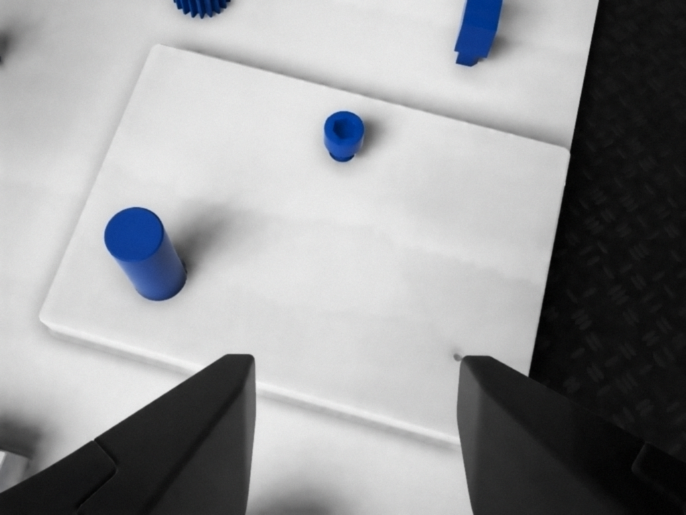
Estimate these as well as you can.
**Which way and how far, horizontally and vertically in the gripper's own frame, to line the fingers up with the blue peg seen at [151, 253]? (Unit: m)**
left 0.051 metres / down 0.011 metres

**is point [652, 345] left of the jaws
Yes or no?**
no

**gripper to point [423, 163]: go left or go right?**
right

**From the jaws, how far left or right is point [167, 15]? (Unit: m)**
left 0.064 metres

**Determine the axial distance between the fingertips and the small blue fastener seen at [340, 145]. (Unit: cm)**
approx. 14.1 centimetres

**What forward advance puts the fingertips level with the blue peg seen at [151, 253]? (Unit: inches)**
approx. 3.8 inches

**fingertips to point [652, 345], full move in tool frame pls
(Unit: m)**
right 0.106 metres / down 0.059 metres / forward 0.136 metres

